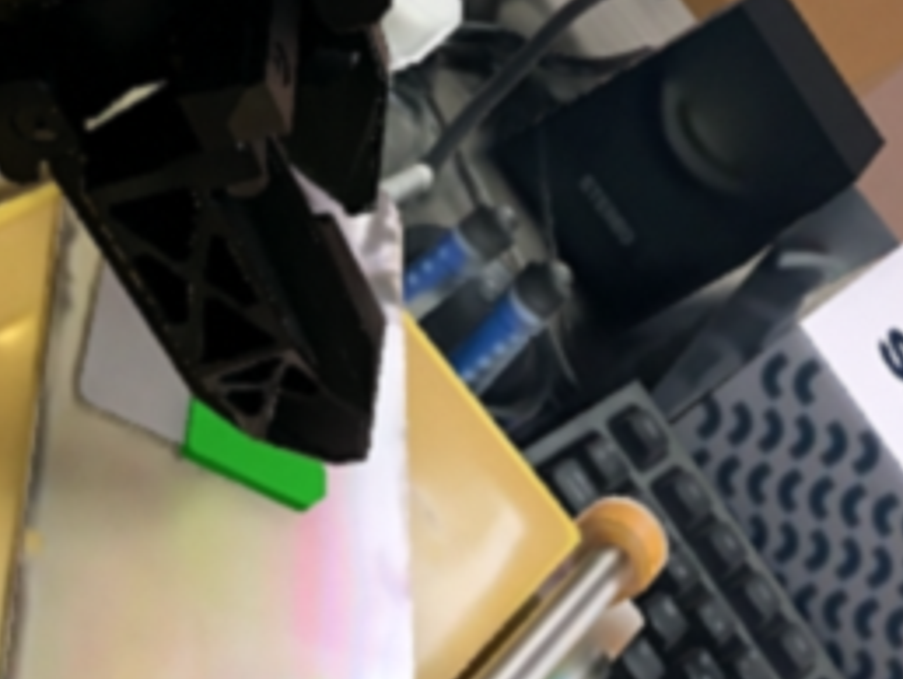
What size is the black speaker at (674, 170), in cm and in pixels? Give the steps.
Physical size ≈ 12.1 cm
Edges: (554, 244), (839, 71)
Apparent size = √((839 − 554)² + (244 − 71)²) = 333 px
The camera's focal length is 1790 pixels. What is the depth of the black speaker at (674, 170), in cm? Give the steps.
Depth = focal length × physical size ÷ apparent size = 1790 × 12.1 ÷ 333 = 65.0 cm
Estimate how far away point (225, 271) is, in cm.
23.4
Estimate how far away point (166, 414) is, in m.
0.296
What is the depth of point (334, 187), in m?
0.311
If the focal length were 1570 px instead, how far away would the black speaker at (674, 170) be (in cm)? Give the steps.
Depth = focal length × physical size ÷ apparent size = 1570 × 12.1 ÷ 333 = 57.0 cm
